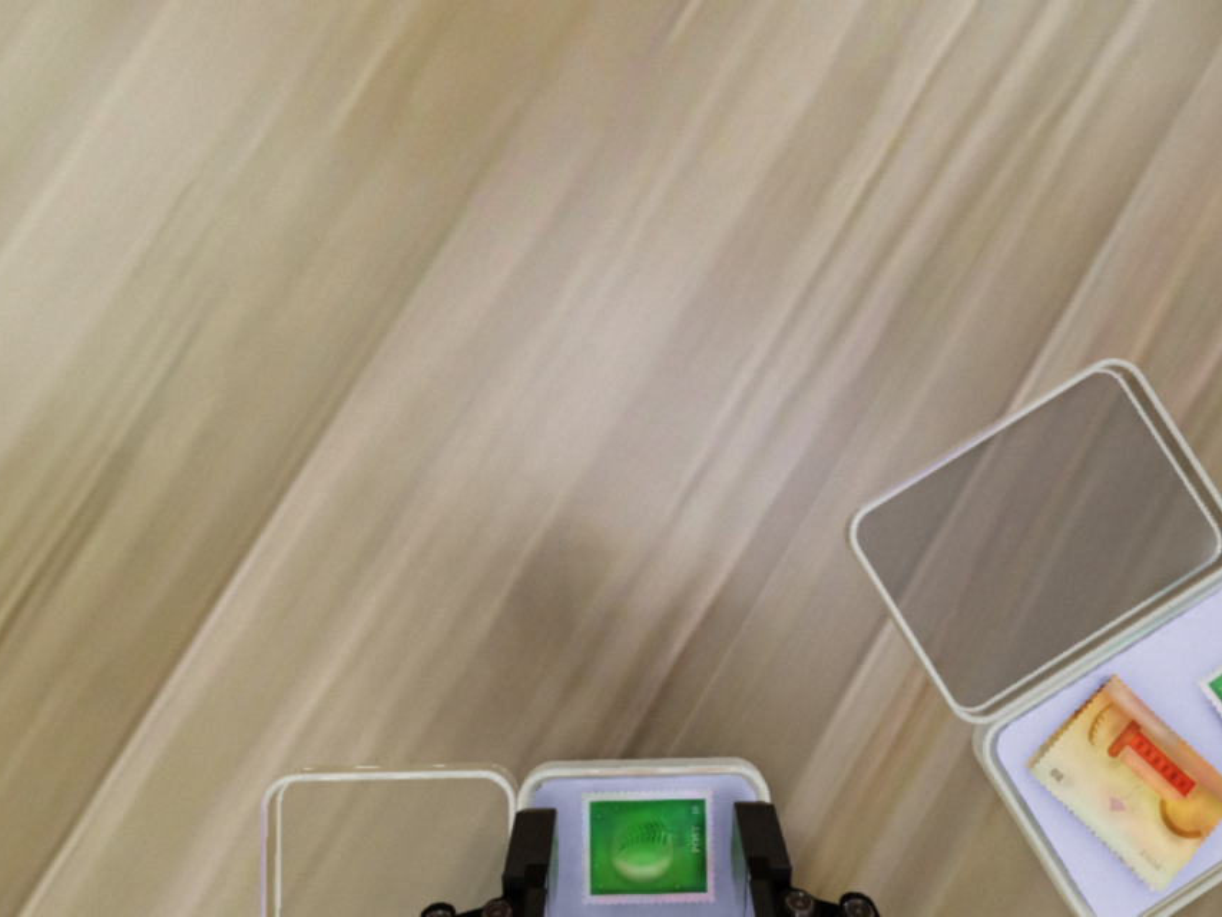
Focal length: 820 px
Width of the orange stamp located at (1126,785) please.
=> 1.5 inches
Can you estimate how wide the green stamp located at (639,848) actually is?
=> 1.2 inches
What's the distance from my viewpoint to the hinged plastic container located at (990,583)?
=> 7.8 inches
